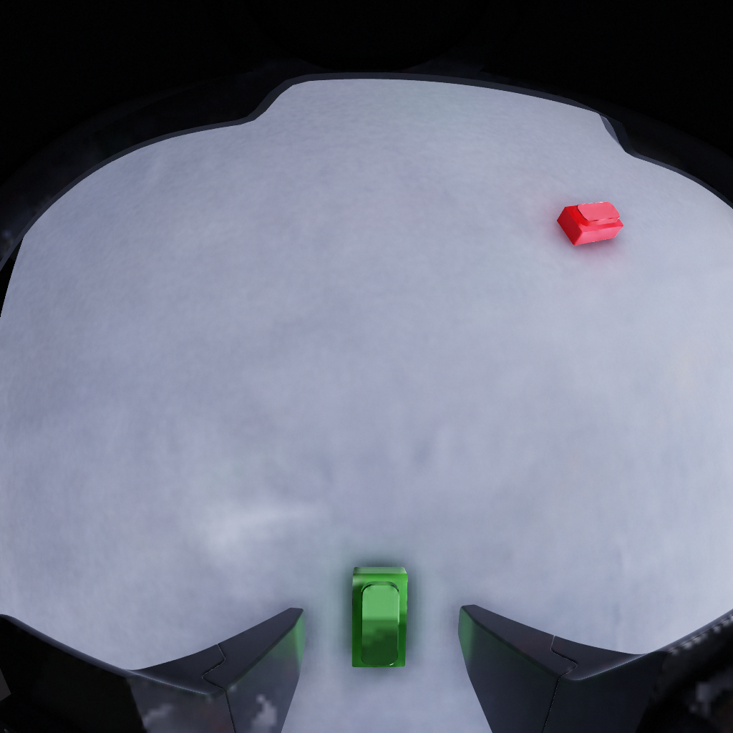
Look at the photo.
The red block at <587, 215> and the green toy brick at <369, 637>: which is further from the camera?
The red block
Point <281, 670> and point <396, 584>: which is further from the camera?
Point <396, 584>
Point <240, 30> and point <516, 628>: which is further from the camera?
Point <516, 628>
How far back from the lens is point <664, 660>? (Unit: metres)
0.023m
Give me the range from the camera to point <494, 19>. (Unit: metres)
0.010m
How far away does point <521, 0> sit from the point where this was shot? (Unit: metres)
0.009m
